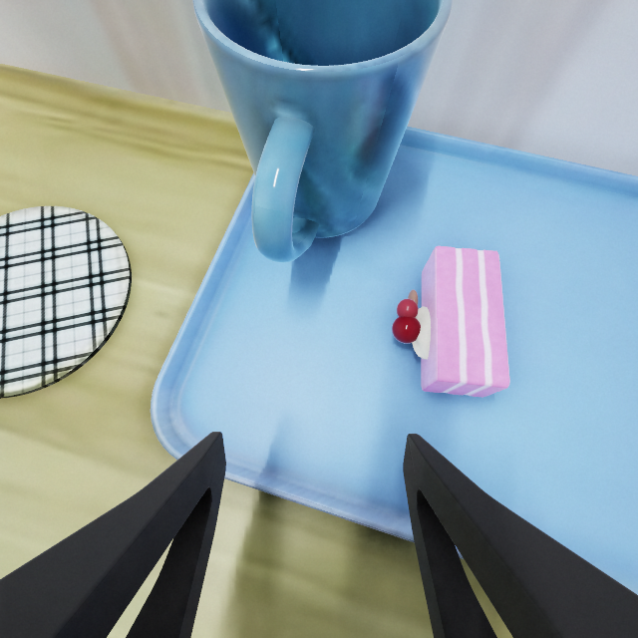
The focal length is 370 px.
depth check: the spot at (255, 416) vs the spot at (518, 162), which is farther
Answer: spot at (518, 162)
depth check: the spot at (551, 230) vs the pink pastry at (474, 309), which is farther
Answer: spot at (551, 230)
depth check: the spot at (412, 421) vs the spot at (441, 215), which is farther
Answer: spot at (441, 215)
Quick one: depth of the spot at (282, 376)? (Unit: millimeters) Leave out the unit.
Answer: 176
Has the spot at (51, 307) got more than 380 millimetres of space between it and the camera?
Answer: No
